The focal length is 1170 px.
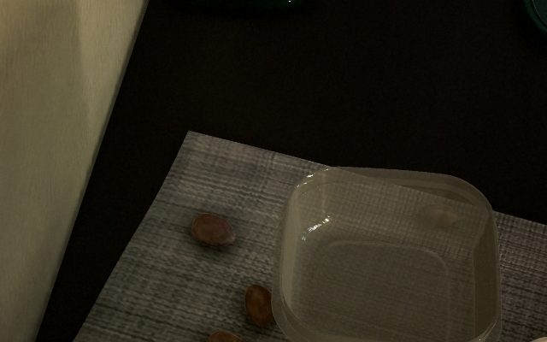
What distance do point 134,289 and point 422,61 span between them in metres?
0.198

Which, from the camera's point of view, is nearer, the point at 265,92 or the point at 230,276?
the point at 230,276

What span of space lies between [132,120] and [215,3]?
9.2cm

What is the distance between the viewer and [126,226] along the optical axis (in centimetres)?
52.1

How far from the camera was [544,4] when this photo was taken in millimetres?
618

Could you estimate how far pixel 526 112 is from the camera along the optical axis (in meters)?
0.574

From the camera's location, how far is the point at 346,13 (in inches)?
24.42

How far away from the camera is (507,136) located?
1.848 ft

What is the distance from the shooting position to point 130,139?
1.823 feet

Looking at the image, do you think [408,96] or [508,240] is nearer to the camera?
[508,240]

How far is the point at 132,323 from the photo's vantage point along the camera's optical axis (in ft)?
1.591

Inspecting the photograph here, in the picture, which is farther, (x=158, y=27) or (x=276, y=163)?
(x=158, y=27)

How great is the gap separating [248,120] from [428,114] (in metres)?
0.088

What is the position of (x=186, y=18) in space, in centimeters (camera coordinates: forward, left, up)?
(61.4, 4.6, 8.0)

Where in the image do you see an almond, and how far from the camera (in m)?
[206,226], 0.509 m

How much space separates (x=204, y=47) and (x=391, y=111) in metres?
0.103

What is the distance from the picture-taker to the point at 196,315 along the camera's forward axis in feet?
1.603

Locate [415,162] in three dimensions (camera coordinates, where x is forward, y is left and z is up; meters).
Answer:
(0.550, -0.067, 0.004)
